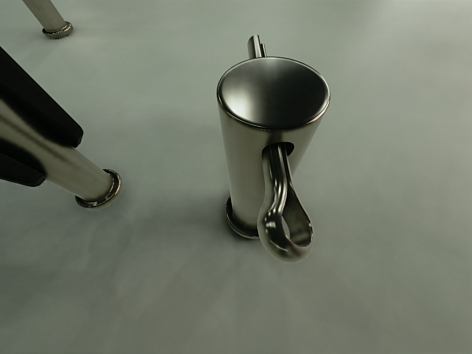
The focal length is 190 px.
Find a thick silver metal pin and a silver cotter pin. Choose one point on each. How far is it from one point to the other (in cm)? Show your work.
Thick silver metal pin: at (269, 85), depth ≈ 3.1 cm
Silver cotter pin: at (276, 159), depth ≈ 2.9 cm
Difference in the image plane ≈ 1.2 cm
Depth difference = 3.1 − 2.9 = 0.2 cm
Total distance = √(difference in the image plane² + depth difference²) = √(1.2² + 0.2²) = 1.2 cm
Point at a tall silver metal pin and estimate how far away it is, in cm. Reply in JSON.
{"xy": [44, 11], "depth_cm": 15.8}
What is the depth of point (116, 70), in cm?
14.5
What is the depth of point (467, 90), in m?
0.12
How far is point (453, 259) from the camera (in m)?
0.07
